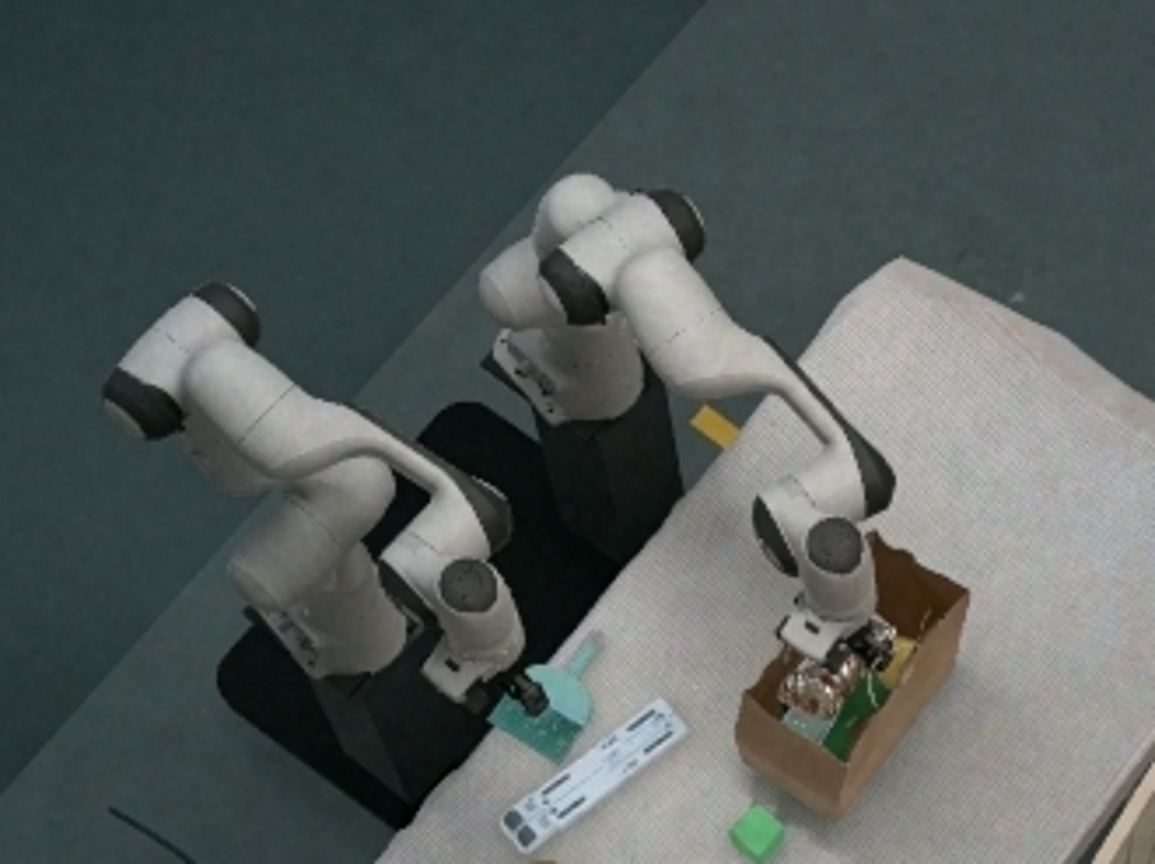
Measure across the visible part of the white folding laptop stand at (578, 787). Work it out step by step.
Physical span ≈ 28.0 cm
Opposite edges: (509, 839), (674, 717)
Apparent span = √((674 − 509)² + (839 − 717)²) = 205 px
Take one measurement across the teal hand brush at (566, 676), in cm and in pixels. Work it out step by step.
Physical span ≈ 19.1 cm
Opposite edges: (524, 741), (598, 629)
Apparent span = √((598 − 524)² + (741 − 629)²) = 134 px
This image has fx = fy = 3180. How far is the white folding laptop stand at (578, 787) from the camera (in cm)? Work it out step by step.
Depth = focal length × physical span ÷ apparent span = 3180 × 28.0 ÷ 205 = 434.3 cm
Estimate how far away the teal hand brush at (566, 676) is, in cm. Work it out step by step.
Depth = focal length × physical span ÷ apparent span = 3180 × 19.1 ÷ 134 = 453.3 cm
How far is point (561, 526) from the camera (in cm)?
510.3
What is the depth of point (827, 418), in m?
3.850
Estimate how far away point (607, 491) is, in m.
4.681
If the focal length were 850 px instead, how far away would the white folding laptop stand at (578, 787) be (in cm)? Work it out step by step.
Depth = focal length × physical span ÷ apparent span = 850 × 28.0 ÷ 205 = 116.1 cm
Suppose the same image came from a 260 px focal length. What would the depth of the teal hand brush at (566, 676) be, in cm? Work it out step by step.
Depth = focal length × physical span ÷ apparent span = 260 × 19.1 ÷ 134 = 37.1 cm
